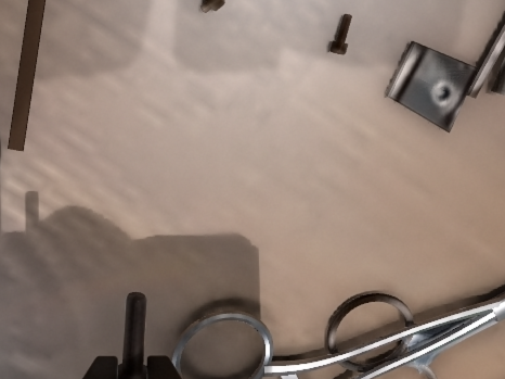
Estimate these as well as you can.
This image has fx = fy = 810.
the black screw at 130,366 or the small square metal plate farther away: the small square metal plate
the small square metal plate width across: 2.3 centimeters
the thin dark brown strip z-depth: 24.1 centimeters
